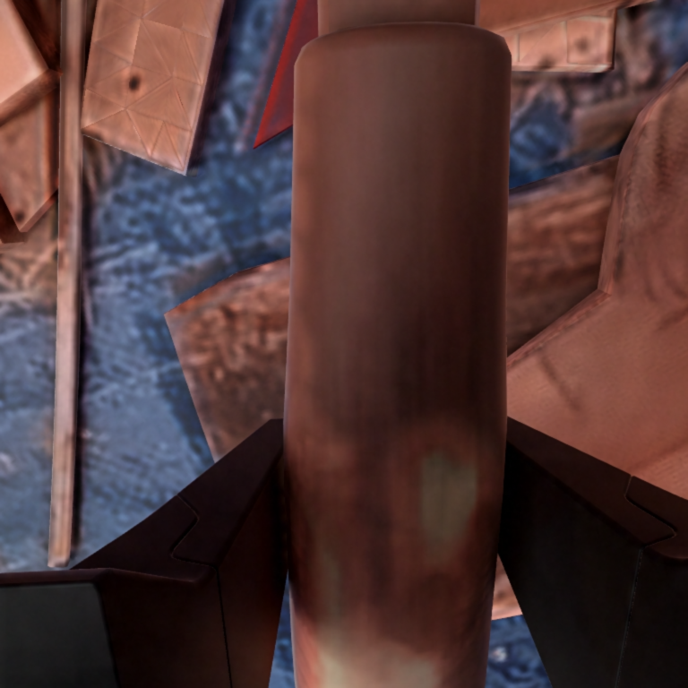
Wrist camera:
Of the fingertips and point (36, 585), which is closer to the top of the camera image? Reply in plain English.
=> The fingertips are closer to the top edge than point (36, 585).
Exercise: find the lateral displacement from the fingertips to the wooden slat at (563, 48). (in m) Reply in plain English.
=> 0.05 m right or so.
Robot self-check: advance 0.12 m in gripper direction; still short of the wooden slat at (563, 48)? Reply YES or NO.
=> NO
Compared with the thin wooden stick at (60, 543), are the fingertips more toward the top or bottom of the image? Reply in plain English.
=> The fingertips are nearer the top of the image than the thin wooden stick at (60, 543).
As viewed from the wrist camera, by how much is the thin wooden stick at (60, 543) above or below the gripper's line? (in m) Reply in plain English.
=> It's 0.08 m down.
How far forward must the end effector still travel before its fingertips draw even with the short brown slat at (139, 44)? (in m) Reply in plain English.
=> About 0.08 m along the axis.
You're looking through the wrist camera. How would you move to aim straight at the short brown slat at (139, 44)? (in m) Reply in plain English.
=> Slide 0.06 m left and 0.08 m up.
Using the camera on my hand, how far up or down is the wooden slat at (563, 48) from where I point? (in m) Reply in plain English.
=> You need 0.07 m up.
